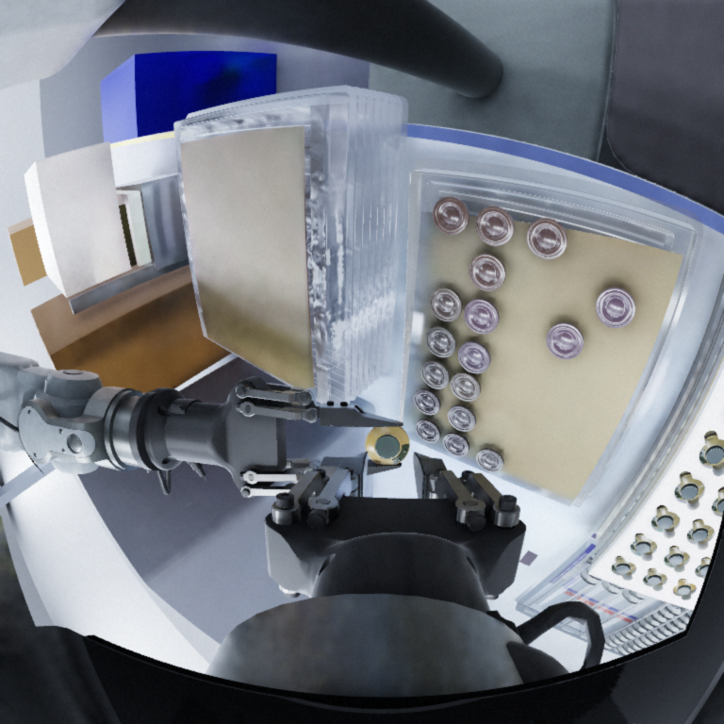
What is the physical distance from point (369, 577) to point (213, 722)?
2.72 inches

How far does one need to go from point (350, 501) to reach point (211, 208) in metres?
0.367

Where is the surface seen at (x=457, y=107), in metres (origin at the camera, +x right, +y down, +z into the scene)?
(0.211, -0.561, 0.664)

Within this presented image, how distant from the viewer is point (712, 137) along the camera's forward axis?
0.279m

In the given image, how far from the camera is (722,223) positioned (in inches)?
6.98

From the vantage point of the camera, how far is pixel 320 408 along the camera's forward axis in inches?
10.16

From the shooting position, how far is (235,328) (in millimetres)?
452

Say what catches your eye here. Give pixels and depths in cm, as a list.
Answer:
- brown sheet [272, 300]: 37.7 cm
- clear plastic tray [605, 203]: 21.6 cm

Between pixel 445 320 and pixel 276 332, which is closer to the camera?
pixel 445 320

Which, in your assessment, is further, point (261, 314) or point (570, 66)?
point (570, 66)

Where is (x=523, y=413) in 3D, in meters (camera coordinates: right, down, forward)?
(0.161, 0.051, 0.342)

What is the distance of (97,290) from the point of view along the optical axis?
1.480ft

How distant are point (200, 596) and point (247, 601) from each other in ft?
0.378

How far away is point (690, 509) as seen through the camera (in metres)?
0.225

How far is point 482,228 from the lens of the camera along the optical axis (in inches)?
10.84

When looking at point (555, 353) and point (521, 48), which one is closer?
point (555, 353)

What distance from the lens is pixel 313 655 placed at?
0.114 ft

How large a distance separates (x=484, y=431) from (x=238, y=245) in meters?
0.335
